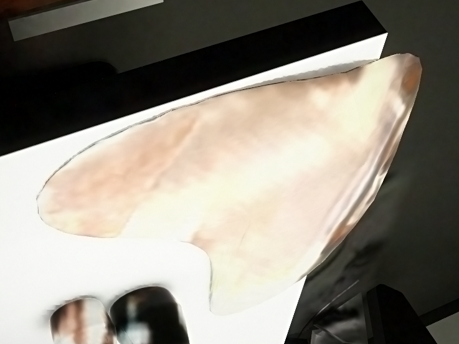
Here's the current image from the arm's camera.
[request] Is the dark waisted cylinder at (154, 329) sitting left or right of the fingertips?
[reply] left
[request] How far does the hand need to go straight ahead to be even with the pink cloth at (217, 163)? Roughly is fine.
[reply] approx. 9in
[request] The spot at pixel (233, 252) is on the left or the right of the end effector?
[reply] right
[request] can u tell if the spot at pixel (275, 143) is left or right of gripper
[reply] right
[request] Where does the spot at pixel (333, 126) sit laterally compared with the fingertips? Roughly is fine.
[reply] right by 3in
